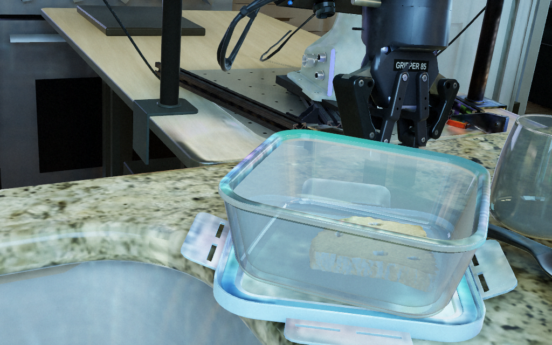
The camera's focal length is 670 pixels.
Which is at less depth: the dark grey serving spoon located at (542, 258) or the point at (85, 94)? dark grey serving spoon located at (542, 258)
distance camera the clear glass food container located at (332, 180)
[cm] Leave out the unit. 53.1
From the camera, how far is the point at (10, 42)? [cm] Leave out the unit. 192.8
